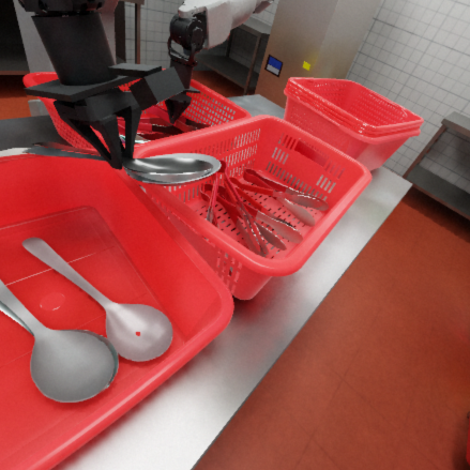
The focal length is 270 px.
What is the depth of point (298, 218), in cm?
66.6
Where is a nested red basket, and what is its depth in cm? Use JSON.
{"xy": [348, 99], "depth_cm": 110.0}
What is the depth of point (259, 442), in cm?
100.0
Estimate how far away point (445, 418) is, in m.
1.26
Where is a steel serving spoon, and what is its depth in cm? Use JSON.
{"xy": [169, 169], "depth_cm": 34.8}
